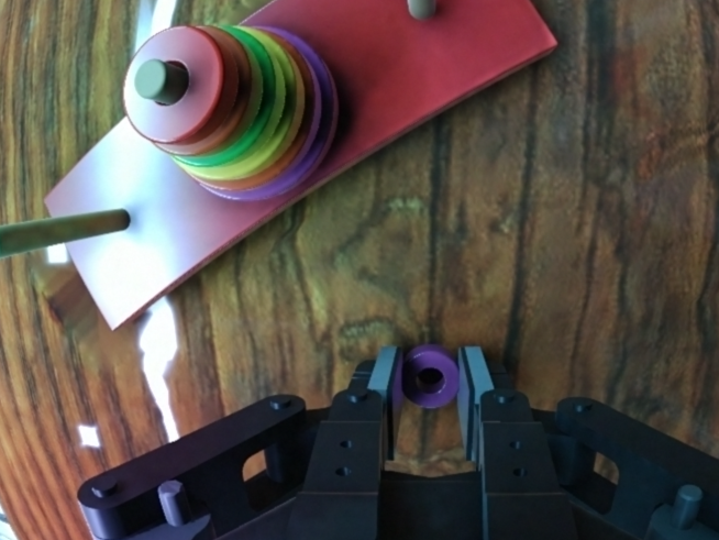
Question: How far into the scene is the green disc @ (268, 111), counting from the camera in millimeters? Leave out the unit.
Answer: 102

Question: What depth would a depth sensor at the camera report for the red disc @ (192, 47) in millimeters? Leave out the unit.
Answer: 85

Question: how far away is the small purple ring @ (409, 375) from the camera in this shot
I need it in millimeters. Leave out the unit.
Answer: 150

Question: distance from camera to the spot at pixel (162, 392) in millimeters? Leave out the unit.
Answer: 175

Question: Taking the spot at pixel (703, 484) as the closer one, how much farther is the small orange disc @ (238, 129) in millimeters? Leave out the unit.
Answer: 35

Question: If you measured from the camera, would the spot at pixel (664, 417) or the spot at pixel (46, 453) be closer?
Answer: spot at pixel (664, 417)

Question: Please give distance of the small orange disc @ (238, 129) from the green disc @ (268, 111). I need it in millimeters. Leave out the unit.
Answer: 9

